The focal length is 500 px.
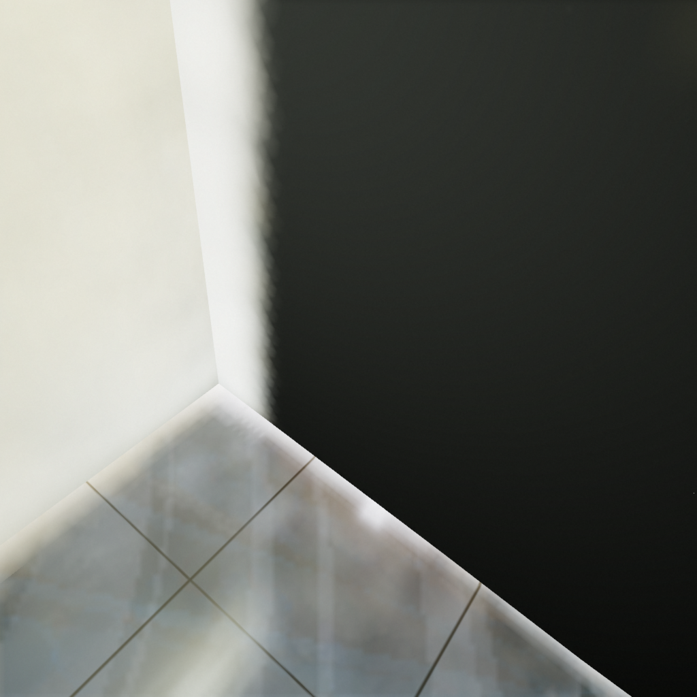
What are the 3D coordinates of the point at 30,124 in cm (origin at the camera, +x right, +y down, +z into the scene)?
(-46.6, -32.7, 72.6)

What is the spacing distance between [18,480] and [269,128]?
89.2 cm

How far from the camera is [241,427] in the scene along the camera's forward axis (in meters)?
1.39

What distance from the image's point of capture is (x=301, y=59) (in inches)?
27.65

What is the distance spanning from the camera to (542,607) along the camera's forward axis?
1.06 m

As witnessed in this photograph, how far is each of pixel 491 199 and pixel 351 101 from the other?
240 mm

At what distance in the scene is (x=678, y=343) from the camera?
1.925 ft

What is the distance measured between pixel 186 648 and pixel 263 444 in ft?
1.65

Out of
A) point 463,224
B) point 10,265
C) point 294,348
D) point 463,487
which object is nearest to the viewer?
point 463,224

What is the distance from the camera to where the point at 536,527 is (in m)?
0.93

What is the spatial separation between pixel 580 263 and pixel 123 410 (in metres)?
1.06

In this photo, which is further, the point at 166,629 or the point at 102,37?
the point at 166,629

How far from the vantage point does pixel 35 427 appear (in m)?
1.02

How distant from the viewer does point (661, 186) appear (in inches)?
20.21

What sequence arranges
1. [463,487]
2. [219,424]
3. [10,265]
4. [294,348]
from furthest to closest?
[219,424] > [294,348] > [463,487] > [10,265]

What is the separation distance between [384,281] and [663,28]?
480 millimetres

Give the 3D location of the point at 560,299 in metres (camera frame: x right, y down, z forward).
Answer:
(0.279, -0.064, 0.652)

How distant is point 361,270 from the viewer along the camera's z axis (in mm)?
855

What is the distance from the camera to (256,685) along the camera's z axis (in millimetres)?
979

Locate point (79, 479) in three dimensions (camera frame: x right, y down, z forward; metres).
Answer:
(-0.657, 0.320, 1.213)

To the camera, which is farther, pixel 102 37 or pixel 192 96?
pixel 192 96

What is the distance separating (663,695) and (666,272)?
902mm
